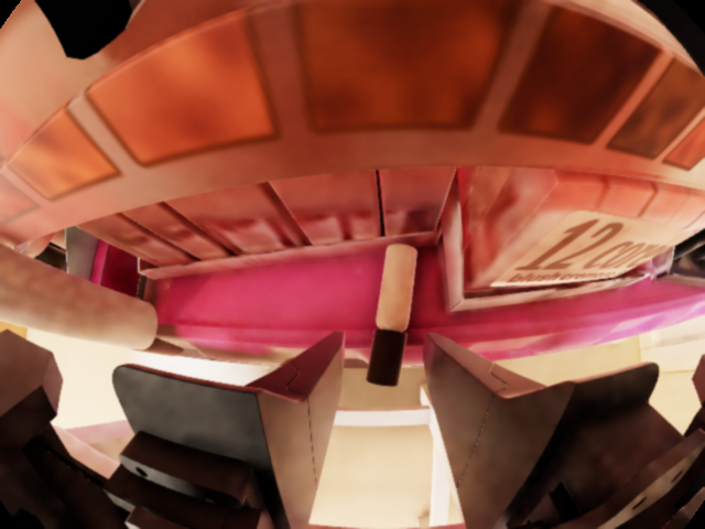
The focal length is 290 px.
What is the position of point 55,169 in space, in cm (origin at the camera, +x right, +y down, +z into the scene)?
(-6.2, -2.0, 3.6)

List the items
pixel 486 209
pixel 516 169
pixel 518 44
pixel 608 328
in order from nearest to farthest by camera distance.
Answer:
pixel 518 44
pixel 516 169
pixel 486 209
pixel 608 328

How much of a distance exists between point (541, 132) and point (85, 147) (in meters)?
0.078

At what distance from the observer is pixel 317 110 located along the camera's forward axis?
1.41 inches

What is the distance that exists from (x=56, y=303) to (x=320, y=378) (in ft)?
0.402

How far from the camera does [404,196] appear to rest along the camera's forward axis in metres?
0.100

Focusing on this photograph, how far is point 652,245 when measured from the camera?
2.89 inches

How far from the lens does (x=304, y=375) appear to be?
65 mm

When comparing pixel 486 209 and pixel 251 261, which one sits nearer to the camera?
pixel 486 209

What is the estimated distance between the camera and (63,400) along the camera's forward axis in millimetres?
585

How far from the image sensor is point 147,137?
0.117 ft

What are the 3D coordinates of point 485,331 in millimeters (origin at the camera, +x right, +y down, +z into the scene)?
(63, 32, 127)

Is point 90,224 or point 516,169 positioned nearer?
point 516,169

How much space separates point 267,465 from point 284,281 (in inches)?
4.55

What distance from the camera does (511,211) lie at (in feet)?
0.227

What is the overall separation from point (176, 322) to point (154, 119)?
0.485 ft

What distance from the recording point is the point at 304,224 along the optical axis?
118mm

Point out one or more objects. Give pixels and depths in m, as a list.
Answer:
- small box [519,238]: 0.070 m
- black-capped tester [391,315]: 0.121 m
